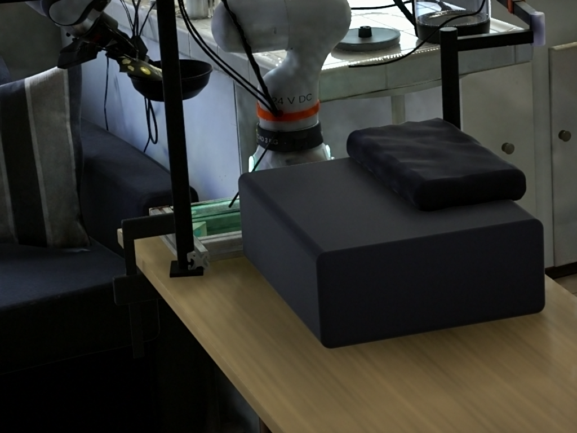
Measured from the camera, the black soft bag at (449,160) is 3.43 metres away.
The scene depth at the surface at (269,175) is 3.57 metres.
As far as I can tell, the surface at (430,235) is 3.23 metres from the camera.
distance from the surface at (430,235) to the black soft bag at (449,160) is roughly 0.24 metres
Of the surface at (205,8) and the surface at (181,210), the camera is closer to the surface at (181,210).
